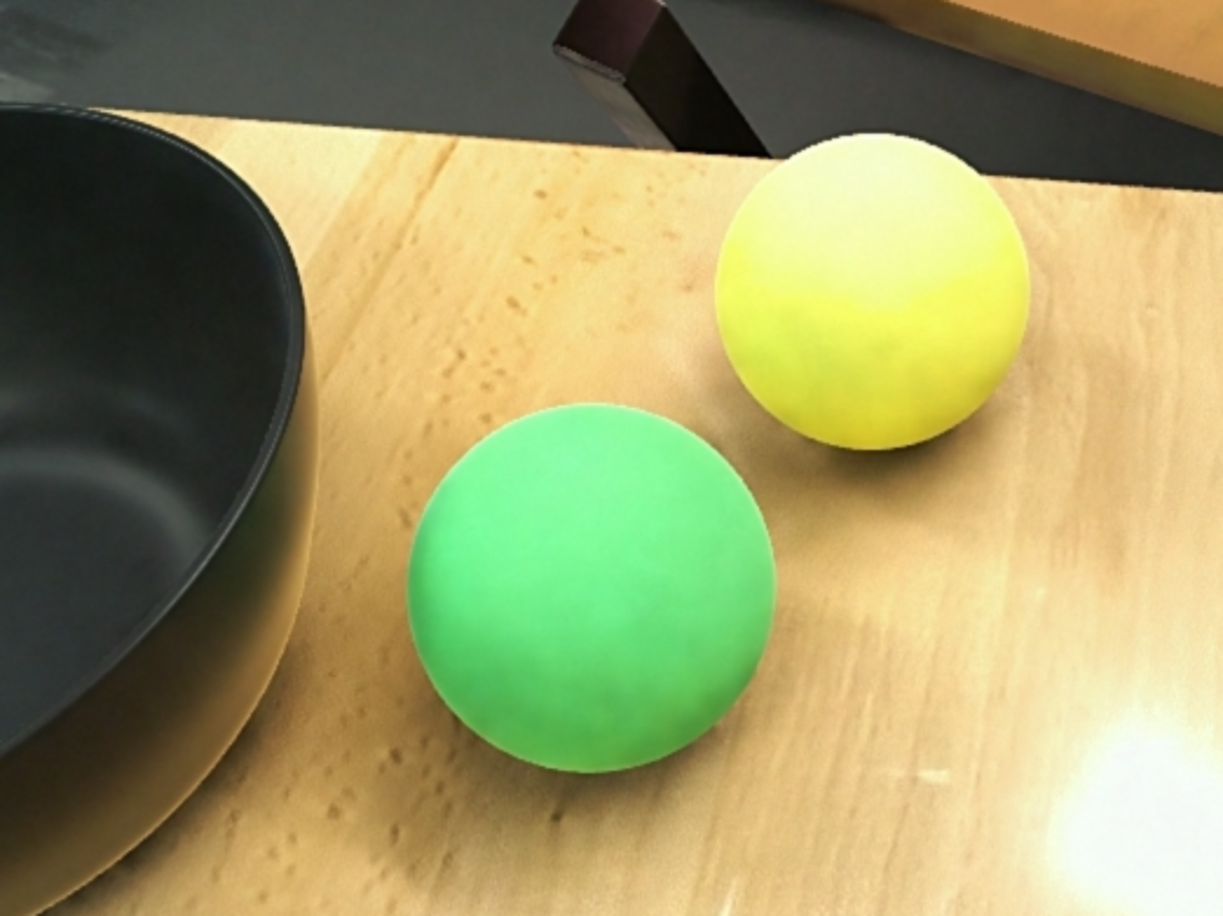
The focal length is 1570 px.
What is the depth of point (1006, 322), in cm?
28.1
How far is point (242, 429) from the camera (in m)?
0.305
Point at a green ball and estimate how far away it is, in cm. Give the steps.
Pixel: (551, 617)
Edge pixels: (591, 403), (591, 773)
Span in the image = 773 − 403 = 370 px
Actual span ≈ 5.8 cm
Depth = focal length × actual span / span in the image = 1570 × 5.8 / 370 = 24.6 cm
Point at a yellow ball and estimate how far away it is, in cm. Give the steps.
Pixel: (837, 333)
Edge pixels: (761, 180), (983, 402)
Span in the image = √((983 − 761)² + (402 − 180)²) = 314 px
Actual span ≈ 5.7 cm
Depth = focal length × actual span / span in the image = 1570 × 5.7 / 314 = 28.5 cm
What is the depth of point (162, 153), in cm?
29.1
